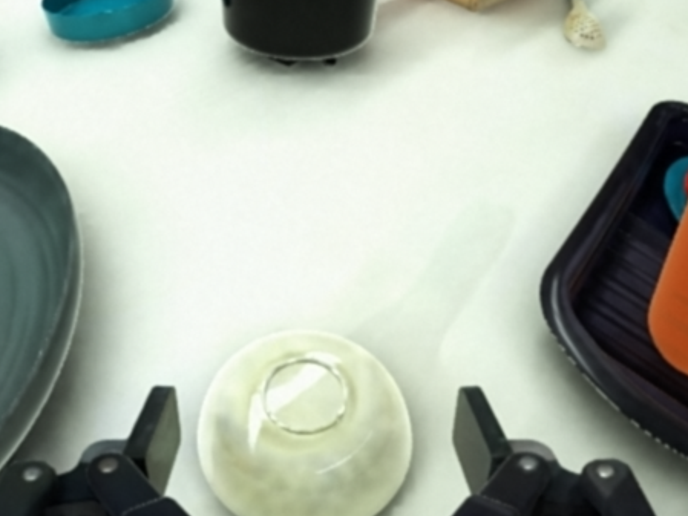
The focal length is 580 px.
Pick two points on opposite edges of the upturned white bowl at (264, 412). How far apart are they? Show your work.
Physical size ≈ 7.4 cm
Edges: (197, 434), (410, 434)
Apparent size = 410 - 197 = 213 px
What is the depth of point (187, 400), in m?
0.222
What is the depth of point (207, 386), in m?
0.226
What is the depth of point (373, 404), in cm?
18.4
